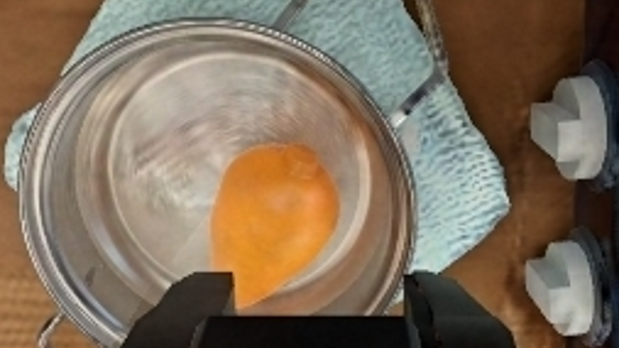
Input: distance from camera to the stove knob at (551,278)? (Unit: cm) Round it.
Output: around 19 cm
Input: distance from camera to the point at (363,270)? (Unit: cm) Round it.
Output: around 20 cm
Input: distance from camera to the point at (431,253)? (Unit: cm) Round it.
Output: around 21 cm
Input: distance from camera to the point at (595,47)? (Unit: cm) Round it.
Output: around 18 cm
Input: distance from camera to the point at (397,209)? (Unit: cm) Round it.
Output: around 17 cm
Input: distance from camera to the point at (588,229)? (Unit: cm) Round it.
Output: around 19 cm
